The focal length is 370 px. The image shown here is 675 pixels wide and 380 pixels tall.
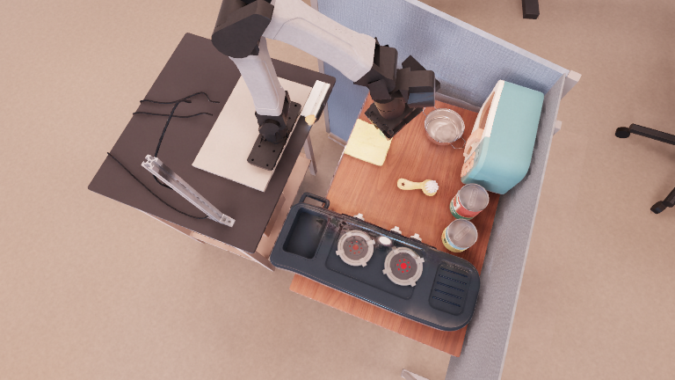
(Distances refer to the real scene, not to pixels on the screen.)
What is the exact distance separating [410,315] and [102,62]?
2060mm

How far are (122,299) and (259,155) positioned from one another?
3.550ft

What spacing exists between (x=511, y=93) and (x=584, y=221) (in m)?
1.095

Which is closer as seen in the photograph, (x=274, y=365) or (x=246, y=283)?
(x=274, y=365)

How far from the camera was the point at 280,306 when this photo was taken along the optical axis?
1513 millimetres

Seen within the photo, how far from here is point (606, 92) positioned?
5.920ft

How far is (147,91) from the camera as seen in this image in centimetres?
188.5

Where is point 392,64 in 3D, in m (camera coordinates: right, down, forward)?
(0.095, -0.217, 0.639)

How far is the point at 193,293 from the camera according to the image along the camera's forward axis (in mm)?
1541

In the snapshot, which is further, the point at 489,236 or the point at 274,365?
the point at 274,365

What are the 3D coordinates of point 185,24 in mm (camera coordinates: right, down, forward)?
(-837, -909, 2025)

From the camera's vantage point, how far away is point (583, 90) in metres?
1.813

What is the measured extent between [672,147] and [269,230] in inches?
73.19

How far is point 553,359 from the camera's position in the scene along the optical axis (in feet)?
4.655

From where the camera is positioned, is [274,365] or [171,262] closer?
[274,365]

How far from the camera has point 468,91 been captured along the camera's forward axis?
0.989 meters

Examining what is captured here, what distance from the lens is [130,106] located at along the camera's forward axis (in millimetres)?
1856
